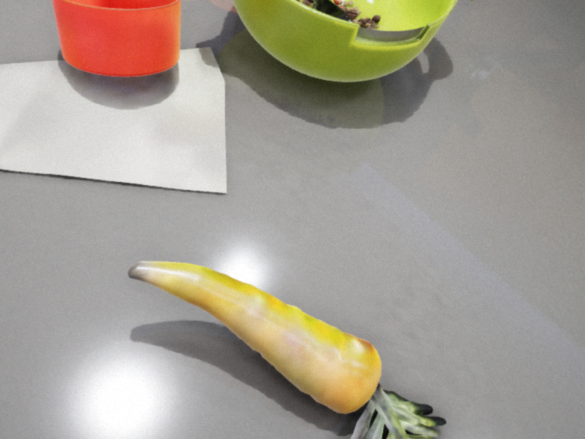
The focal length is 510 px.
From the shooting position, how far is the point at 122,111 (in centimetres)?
37.3

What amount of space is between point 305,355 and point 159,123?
21.0 centimetres

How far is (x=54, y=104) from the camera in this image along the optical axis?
1.176 feet

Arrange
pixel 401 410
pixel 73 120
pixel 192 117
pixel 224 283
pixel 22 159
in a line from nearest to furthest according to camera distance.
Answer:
pixel 224 283 → pixel 401 410 → pixel 22 159 → pixel 73 120 → pixel 192 117

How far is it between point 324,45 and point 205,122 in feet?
0.345

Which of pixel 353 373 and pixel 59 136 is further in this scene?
pixel 59 136

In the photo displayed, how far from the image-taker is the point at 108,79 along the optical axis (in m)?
0.386

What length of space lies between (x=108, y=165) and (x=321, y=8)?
0.807 feet

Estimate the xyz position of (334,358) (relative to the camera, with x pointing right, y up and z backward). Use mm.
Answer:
(21, -71, -260)

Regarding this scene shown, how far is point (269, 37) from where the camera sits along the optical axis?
0.387 metres

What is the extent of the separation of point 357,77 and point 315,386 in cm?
25.0

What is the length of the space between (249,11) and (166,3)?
0.219ft

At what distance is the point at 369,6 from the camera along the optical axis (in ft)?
1.633

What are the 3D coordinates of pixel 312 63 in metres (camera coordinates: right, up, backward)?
(0.015, 0.119, -0.390)

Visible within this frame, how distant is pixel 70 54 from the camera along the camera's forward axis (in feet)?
1.153

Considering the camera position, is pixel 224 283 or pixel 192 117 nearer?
pixel 224 283

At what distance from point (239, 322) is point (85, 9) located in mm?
225

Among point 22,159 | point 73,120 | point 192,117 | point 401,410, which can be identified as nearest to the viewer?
point 401,410

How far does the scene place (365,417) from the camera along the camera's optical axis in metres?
0.274

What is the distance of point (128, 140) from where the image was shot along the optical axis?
1.173 ft

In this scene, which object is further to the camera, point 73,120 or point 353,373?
point 73,120

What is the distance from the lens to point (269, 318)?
0.258 meters

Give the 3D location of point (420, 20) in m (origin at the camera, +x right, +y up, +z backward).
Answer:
(0.116, 0.180, -0.462)
